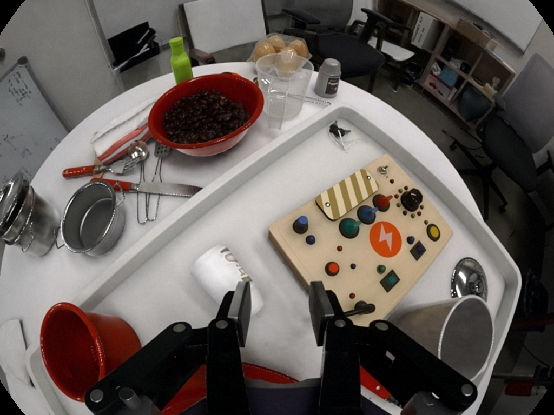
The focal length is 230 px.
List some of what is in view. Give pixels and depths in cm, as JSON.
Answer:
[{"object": "desk chair", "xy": [495, 135], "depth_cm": 88.5}, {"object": "red bowl", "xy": [244, 95], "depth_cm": 30.9}, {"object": "low steel pot", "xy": [88, 220], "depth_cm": 24.1}, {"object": "steel saucepan", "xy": [28, 198], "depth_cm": 17.0}]

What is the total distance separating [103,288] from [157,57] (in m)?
1.151

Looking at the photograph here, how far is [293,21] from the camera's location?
3.067 feet

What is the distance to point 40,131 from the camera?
596 millimetres

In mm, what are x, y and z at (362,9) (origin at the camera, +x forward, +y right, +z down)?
(950, 537, -1237)

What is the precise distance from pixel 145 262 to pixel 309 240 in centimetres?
18.2

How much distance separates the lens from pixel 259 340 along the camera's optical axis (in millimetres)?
196

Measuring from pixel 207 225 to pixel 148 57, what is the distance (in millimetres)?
988

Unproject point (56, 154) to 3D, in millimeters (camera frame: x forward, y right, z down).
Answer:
(295, -453, -108)

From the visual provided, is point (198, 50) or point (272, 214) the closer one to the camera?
point (272, 214)

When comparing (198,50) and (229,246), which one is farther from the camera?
(198,50)

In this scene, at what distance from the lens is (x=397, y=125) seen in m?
0.358

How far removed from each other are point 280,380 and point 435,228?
0.787 ft

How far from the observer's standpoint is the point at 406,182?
0.843ft

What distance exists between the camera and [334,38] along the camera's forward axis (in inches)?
45.24

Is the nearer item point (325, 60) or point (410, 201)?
point (410, 201)

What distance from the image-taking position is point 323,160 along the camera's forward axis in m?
0.299

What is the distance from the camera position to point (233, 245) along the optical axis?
0.240 meters
